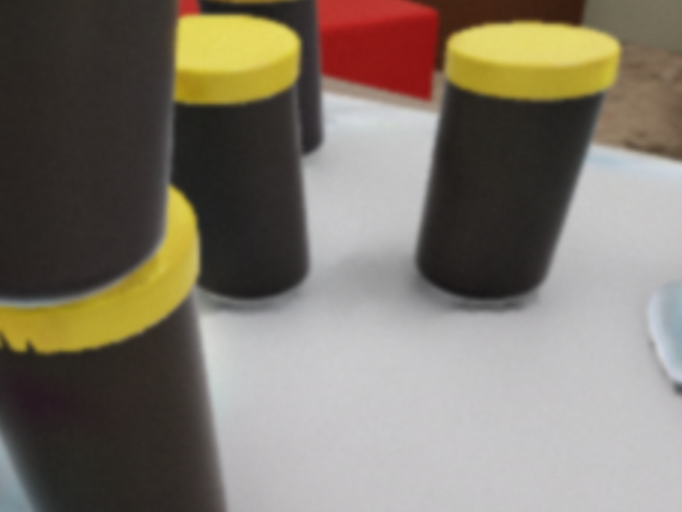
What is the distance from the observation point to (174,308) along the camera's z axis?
11.7 centimetres

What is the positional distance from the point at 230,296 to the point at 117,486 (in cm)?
8.1

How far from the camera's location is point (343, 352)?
0.626 ft

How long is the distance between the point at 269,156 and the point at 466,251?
44 millimetres

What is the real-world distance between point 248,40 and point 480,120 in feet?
0.152

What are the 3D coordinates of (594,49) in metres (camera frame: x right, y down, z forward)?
(0.047, -0.038, 0.194)

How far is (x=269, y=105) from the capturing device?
0.606 ft

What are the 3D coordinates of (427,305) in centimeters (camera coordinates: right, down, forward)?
(1.8, 1.0, 20.8)

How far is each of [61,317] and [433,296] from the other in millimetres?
115

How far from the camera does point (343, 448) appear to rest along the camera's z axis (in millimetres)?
166

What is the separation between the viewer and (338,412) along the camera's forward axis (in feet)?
0.571

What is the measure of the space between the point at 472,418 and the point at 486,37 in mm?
77

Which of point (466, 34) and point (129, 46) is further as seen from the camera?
point (466, 34)

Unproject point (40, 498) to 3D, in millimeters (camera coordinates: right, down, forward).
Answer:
(-39, 32, 126)

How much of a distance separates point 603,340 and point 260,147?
3.00 inches

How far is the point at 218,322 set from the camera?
0.198 metres

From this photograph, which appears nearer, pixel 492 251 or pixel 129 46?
pixel 129 46

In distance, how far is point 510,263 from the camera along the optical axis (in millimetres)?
202

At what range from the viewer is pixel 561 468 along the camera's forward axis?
16.4cm

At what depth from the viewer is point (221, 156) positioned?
18.5cm
